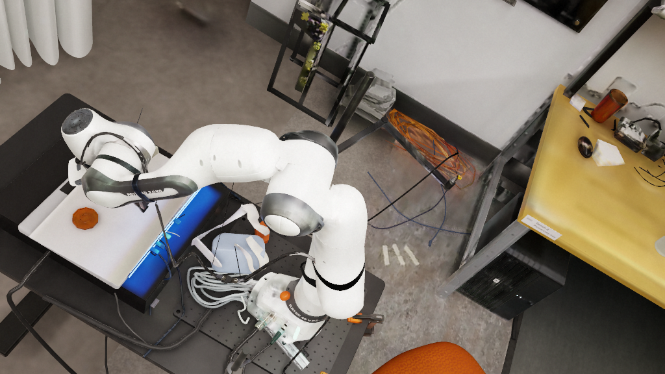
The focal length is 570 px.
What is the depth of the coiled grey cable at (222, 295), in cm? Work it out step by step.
True size ≈ 16.2 cm
Endpoints: (188, 287), (244, 300)
Apparent size = √((244 − 188)² + (300 − 287)²) = 57 px
Depth = focal length × true size / apparent size = 570 × 16.2 / 57 = 162.0 cm
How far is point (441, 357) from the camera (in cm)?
193.4
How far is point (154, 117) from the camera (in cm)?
278.2
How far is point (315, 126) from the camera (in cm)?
308.6
